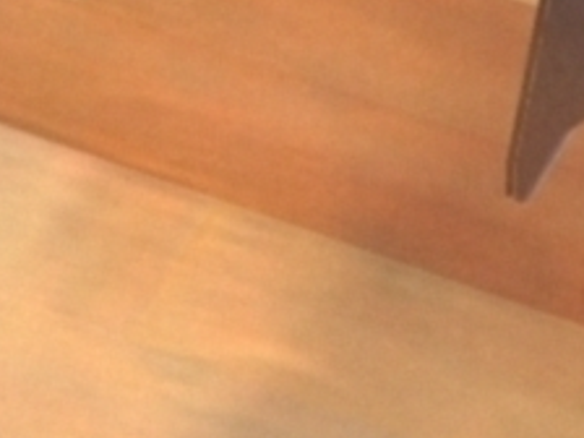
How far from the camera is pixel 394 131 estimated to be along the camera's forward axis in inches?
24.20

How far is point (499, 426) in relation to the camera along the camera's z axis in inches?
22.64

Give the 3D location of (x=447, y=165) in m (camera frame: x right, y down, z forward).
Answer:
(0.023, -0.008, 0.610)

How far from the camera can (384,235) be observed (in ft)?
1.967

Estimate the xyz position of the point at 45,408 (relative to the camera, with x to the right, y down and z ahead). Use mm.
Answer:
(-35, 27, 574)

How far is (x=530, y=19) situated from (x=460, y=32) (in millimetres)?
12

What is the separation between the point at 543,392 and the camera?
0.580 meters

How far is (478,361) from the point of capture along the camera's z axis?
58.3 centimetres

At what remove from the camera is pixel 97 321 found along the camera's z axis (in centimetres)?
58.6

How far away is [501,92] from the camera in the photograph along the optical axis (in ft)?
2.039

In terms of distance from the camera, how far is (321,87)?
2.036ft

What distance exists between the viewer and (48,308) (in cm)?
58.7

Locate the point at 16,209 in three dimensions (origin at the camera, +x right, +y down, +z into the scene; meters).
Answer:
(-0.041, -0.001, 0.600)
